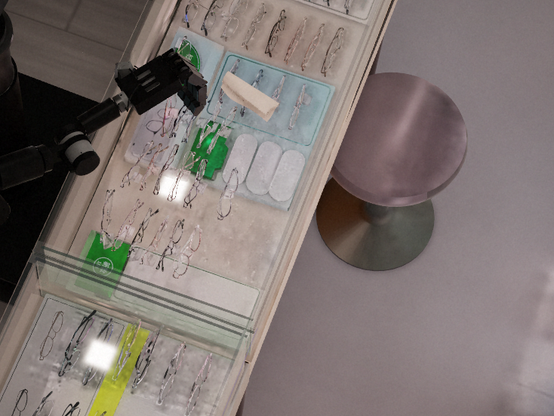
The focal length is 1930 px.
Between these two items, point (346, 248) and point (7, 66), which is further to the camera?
point (346, 248)

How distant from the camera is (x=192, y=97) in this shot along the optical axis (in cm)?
452.0

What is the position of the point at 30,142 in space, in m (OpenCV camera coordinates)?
(-0.657, -0.175, 5.130)

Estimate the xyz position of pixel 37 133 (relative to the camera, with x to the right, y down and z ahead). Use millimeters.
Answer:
(-640, -200, 5142)

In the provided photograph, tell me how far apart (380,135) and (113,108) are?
2.911 ft

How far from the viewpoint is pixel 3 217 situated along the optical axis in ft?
13.811

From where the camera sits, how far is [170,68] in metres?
4.426

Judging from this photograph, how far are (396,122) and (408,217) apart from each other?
532mm

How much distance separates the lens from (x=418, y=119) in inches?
198.11

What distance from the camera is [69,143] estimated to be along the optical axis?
4358 mm

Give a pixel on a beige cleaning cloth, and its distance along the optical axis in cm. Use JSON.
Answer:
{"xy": [262, 108], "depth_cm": 459.0}

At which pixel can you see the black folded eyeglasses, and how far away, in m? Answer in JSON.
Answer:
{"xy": [135, 256], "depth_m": 4.427}

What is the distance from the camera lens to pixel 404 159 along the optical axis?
4.981m

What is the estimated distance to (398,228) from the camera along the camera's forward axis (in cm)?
547.1

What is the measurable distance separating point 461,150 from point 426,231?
0.537 m

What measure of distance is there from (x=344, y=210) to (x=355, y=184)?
534 millimetres

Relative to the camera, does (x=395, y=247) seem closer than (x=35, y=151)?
No

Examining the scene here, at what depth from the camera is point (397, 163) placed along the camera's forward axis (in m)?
4.977
